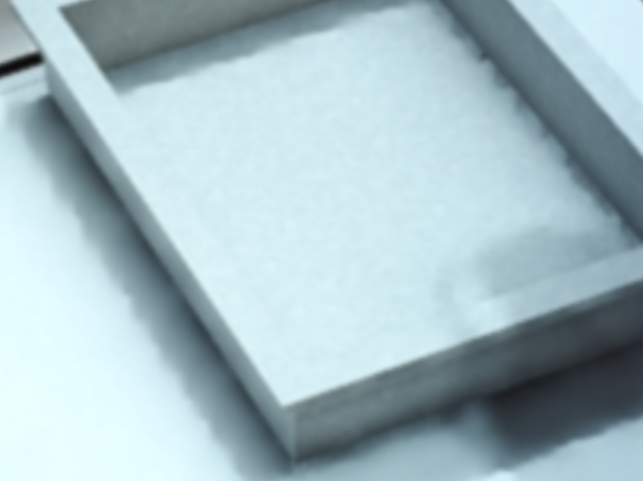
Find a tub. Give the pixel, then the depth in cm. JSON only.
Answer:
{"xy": [388, 210], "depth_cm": 174.5}

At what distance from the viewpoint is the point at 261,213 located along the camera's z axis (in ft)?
5.72

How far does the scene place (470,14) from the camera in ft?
6.06

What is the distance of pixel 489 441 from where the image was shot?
1620 mm

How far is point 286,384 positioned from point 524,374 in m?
0.15

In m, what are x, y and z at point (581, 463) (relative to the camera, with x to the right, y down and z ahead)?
(0.137, 0.118, 1.608)

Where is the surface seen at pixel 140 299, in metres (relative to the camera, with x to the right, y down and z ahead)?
(-0.101, 0.033, 1.700)

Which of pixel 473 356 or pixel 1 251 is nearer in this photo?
pixel 473 356

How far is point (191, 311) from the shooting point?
1.69m

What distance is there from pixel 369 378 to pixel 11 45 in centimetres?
41.2

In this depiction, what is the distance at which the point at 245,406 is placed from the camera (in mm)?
1639

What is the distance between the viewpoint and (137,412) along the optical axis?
163.5 centimetres

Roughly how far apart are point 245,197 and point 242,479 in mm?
215

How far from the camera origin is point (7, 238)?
173.6cm

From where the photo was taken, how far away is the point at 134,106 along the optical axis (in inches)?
71.39

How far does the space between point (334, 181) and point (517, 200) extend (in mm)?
106
